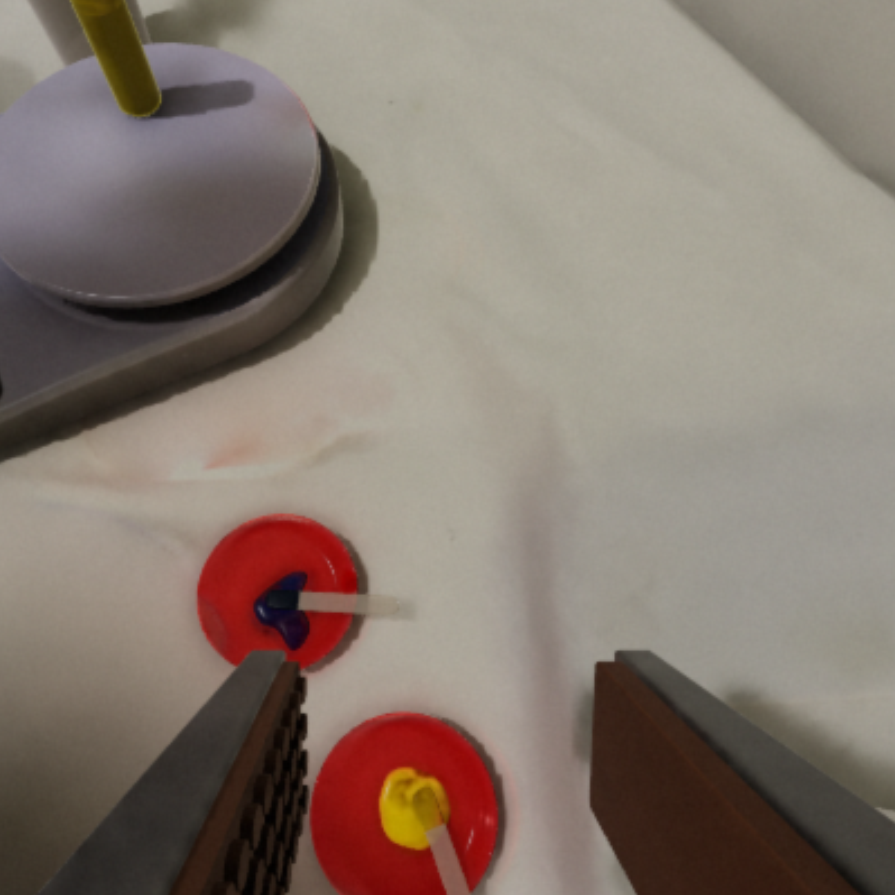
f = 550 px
claw alignment to the red dish seen at (389, 763): 0.9 centimetres to the left; 7.4 centimetres down
fingertip offset to the lilac kitchen scale seen at (207, 220): 8.1 centimetres to the left; 12.3 centimetres up; 16.4 centimetres forward
pixel (223, 3) position wrt fingertips: 10.6 centimetres to the left; 29.0 centimetres up; 28.6 centimetres forward
remaining gripper advance to the yellow tipped stick seen at (447, 864): 9.5 centimetres
Euclidean distance to the blue tipped stirring stick seen at (344, 602) from fingertips: 13.4 centimetres
Euclidean distance to the yellow capped tube seen at (111, 25) from fingertips: 26.9 centimetres
pixel (21, 122) L-R distance from jaws: 16.7 centimetres to the left
the yellow tipped stick seen at (447, 864) vertical offset from gripper line, end-effector frame: 9.8 centimetres down
